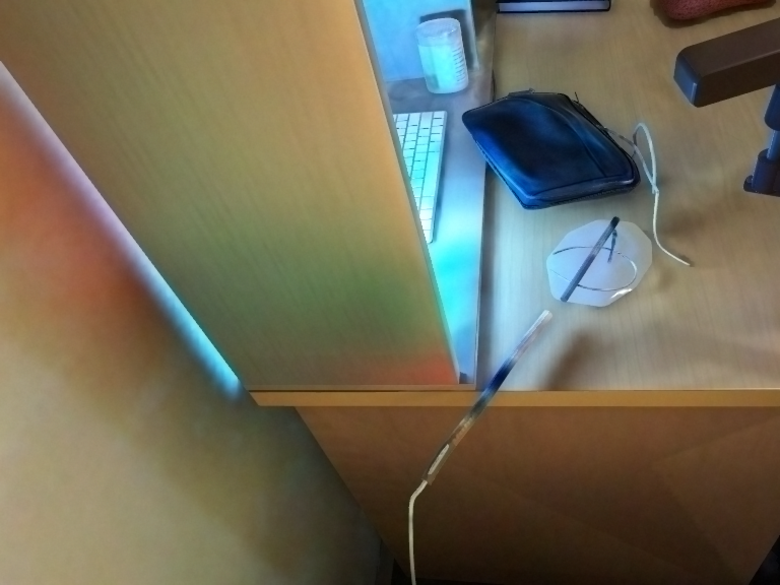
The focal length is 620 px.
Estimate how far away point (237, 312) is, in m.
0.569
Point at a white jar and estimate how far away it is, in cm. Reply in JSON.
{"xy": [440, 72], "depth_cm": 93.6}
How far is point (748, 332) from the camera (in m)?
0.587
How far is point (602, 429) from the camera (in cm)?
69.1
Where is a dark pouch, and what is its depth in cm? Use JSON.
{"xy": [544, 135], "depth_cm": 76.4}
